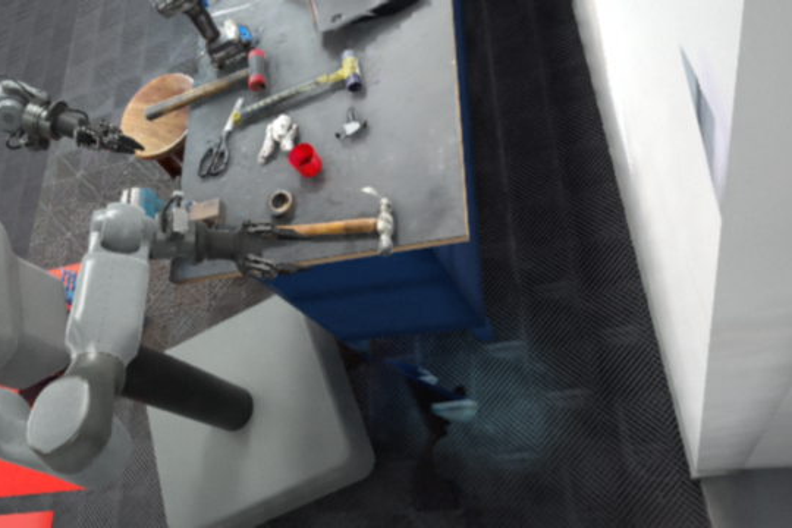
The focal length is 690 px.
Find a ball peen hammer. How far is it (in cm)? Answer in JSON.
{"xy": [333, 226], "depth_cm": 129.0}
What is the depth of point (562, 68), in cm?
228.1
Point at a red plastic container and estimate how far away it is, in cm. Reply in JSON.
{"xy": [304, 150], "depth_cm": 138.3}
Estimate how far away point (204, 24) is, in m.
1.50
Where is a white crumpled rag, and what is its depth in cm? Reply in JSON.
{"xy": [279, 132], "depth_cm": 141.4}
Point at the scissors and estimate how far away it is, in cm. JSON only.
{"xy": [217, 147], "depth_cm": 149.6}
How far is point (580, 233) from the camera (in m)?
2.05
